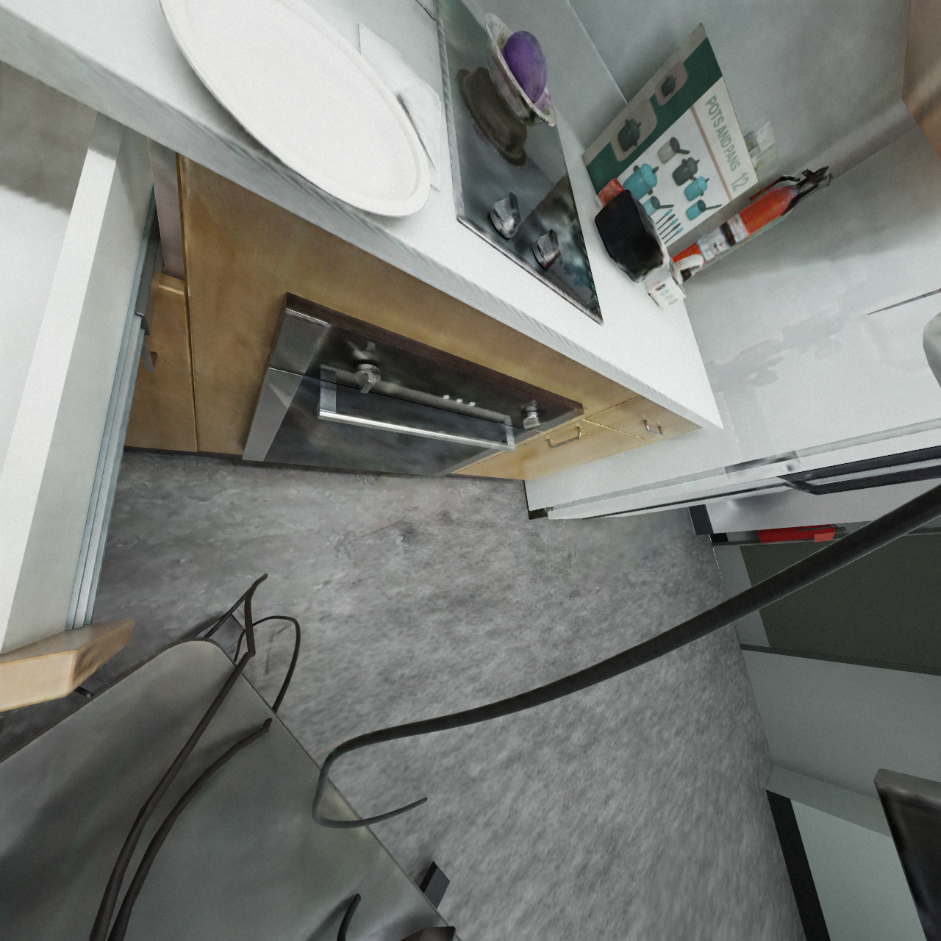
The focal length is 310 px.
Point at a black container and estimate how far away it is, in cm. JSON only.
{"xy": [626, 226], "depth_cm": 61.3}
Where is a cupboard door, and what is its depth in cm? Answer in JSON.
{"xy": [567, 454], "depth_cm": 113.0}
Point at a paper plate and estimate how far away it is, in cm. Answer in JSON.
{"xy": [339, 128], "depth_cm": 25.4}
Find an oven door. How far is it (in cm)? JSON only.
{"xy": [423, 442], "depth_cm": 78.7}
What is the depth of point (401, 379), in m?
0.501
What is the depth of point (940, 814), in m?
0.094
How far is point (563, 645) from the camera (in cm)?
153.9
